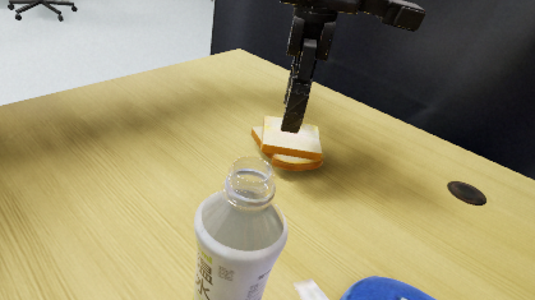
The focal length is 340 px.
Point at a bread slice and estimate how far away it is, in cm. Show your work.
Pixel: (284, 143)
Edges: (262, 133), (320, 142)
Span in pixels = sqrt((320 - 262)**2 + (142 - 133)**2) = 59 px
Physical span ~ 9.6 cm
Distance from the camera = focal length * physical span / span in pixels = 340 * 9.6 / 59 = 55.3 cm
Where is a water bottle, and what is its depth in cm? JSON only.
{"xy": [256, 235], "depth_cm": 20.2}
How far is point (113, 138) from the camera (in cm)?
57.5
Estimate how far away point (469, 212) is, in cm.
51.8
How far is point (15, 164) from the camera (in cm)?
49.8
